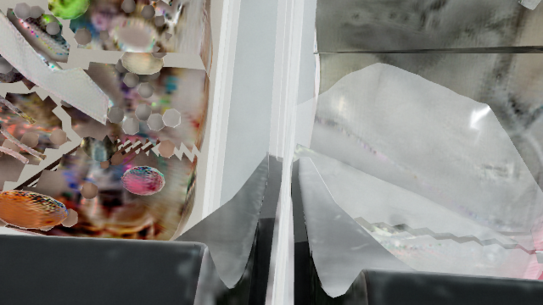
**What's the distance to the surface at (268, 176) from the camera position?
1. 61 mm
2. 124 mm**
2

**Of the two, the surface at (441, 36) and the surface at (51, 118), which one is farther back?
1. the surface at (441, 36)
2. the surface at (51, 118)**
2

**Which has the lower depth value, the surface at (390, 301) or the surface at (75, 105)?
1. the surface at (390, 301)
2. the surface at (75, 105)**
1

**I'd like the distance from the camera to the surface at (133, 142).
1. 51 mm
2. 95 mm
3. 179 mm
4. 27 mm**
3

